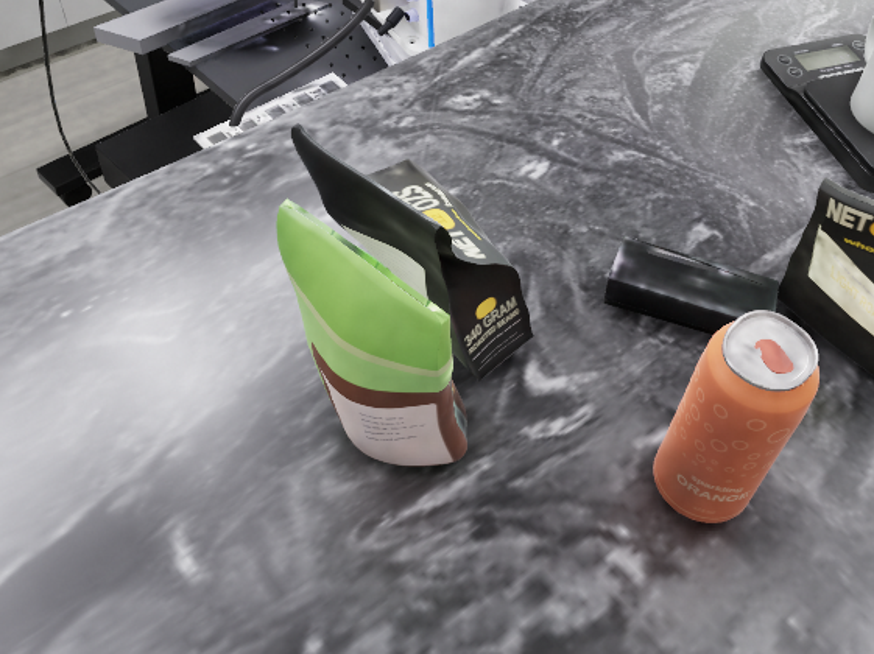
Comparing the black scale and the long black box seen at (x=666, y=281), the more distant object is the black scale.
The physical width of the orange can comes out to 0.063 meters.
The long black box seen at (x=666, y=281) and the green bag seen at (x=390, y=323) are 0.290 meters apart.
